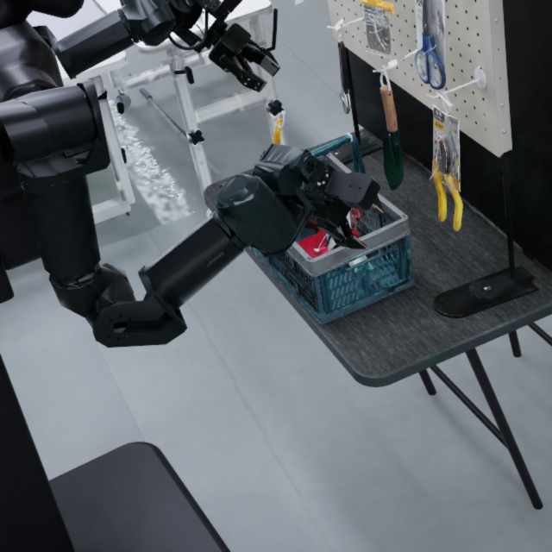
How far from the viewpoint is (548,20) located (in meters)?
1.669

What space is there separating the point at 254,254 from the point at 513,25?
69.1 centimetres

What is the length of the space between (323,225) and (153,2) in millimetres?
674

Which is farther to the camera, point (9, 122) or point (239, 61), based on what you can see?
point (239, 61)

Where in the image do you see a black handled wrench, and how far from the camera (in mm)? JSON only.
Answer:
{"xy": [347, 105], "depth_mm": 2115}

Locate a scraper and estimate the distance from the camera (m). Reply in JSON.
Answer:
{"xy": [380, 9], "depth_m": 1.825}

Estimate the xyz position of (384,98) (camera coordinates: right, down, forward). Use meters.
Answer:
(0.188, -0.308, 1.941)

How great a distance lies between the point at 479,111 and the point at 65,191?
0.726 meters

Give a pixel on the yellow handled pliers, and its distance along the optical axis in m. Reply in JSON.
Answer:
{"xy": [450, 180], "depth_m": 1.849}

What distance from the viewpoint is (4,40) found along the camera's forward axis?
1.565 m

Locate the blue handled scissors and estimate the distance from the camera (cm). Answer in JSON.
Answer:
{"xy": [428, 30], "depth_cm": 169.7}

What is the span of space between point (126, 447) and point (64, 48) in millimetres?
905

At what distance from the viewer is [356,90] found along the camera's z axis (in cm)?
246.4

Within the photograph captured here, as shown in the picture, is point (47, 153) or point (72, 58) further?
point (72, 58)

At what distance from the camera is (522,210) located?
1.989 m

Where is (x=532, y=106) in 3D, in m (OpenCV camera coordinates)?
(0.415, -0.274, 1.806)

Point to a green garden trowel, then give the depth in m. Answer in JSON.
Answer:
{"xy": [394, 174], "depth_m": 2.049}

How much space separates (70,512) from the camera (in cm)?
238.0

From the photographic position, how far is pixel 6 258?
5.664 feet

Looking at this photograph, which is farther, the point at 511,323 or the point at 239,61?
the point at 239,61

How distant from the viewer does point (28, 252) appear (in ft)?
5.704

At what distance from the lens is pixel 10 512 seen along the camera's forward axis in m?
1.990
